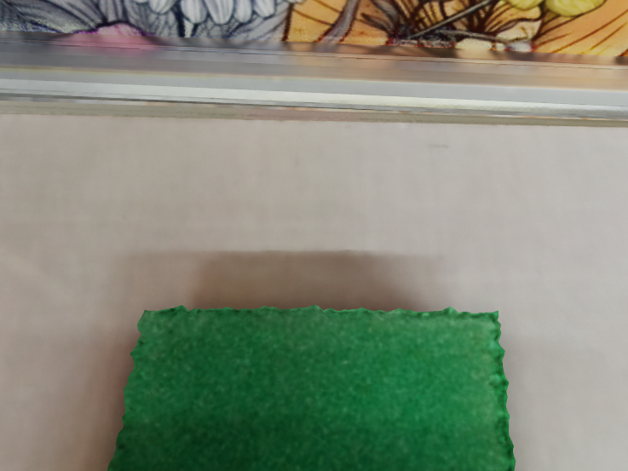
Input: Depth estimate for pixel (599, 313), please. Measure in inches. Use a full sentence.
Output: The distance between the lens and pixel (599, 313) is 6 in.
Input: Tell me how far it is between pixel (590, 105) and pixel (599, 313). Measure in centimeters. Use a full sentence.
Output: In the real scene, pixel (590, 105) and pixel (599, 313) are separated by 22 cm, point to point.
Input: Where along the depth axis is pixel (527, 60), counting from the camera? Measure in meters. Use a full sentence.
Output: Pixel (527, 60) lies at roughly 0.31 m from the camera.
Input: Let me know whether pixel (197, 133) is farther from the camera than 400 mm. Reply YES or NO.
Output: NO.
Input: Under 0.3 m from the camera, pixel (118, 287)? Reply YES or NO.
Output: YES.
